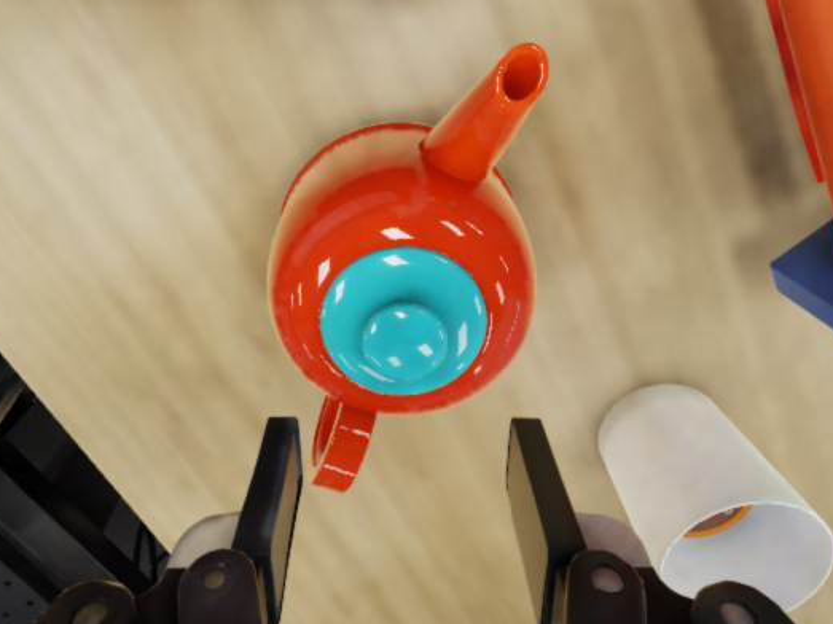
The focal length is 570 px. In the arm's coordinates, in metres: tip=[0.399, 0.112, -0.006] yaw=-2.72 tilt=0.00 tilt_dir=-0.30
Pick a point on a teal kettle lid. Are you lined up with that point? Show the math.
Teal kettle lid: at (408, 293)
Spot straight below the gripper: (399, 355)
Gap right in the image ≈ 0.003 m
Gap up in the image ≈ 0.016 m
Image right, in the arm's axes = (cos(yaw), sin(yaw)) = (cos(-2.72), sin(-2.72)) = (-0.912, -0.409)
Image up, in the arm's axes = (-sin(yaw), cos(yaw)) = (0.409, -0.912)
Move = gap right * image right + gap up * image up = 0.003 * (-0.912, -0.409) + 0.016 * (0.409, -0.912) = (0.004, -0.016) m
Goal = tip + move = (0.399, 0.112) + (0.004, -0.016) = (0.403, 0.096) m
Length of the move = sqrt(0.004^2 + (-0.016)^2) = 0.016 m
Lined up (within 0.02 m)? 0.016 < 0.02, so yes
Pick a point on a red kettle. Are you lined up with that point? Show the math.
Red kettle: at (448, 179)
Spot straight below the gripper: (399, 355)
Gap right in the image ≈ 0.017 m
Gap up in the image ≈ 0.049 m
Image right, in the arm's axes = (cos(yaw), sin(yaw)) = (cos(-2.72), sin(-2.72)) = (-0.912, -0.409)
Image up, in the arm's axes = (-sin(yaw), cos(yaw)) = (0.409, -0.912)
Move = gap right * image right + gap up * image up = 0.017 * (-0.912, -0.409) + 0.049 * (0.409, -0.912) = (0.005, -0.052) m
Goal = tip + move = (0.399, 0.112) + (0.005, -0.052) = (0.404, 0.060) m
Length of the move = sqrt(0.005^2 + (-0.052)^2) = 0.052 m
Lined up (within 0.02 m)? 0.052 >= 0.02, so no
